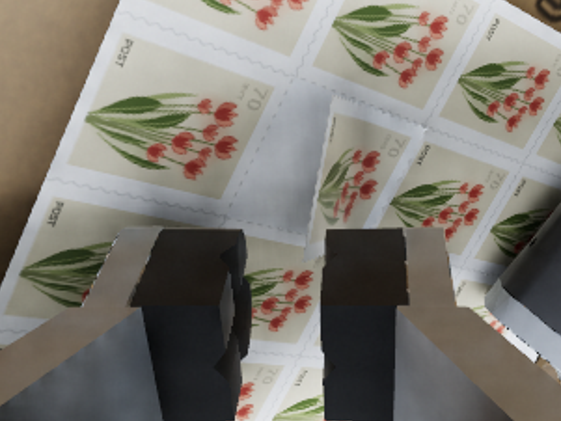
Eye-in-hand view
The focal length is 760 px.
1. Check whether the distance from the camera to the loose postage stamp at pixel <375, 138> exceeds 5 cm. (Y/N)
Y
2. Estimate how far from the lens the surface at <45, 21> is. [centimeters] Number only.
9.4
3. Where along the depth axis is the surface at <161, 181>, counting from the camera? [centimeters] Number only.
10.2
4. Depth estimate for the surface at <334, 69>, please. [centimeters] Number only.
10.3
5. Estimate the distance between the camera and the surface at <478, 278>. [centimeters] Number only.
14.0
